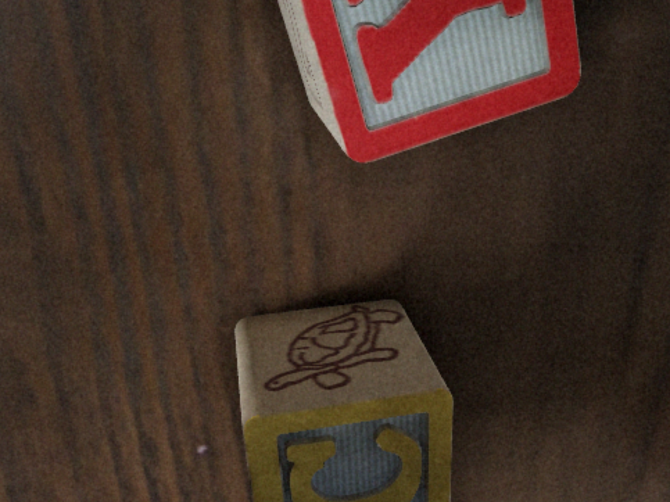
The 3D distance between the spot at column 63, row 494 and the spot at column 350, row 3 comes to 4.0 inches.
The depth of the yellow block located at column 368, row 393 is 3.8 inches.
The camera is separated from the spot at column 405, row 47 by 3.1 inches.
Looking at the spot at column 350, row 3 and the spot at column 200, row 351, what sits nearer the lens is the spot at column 350, row 3.
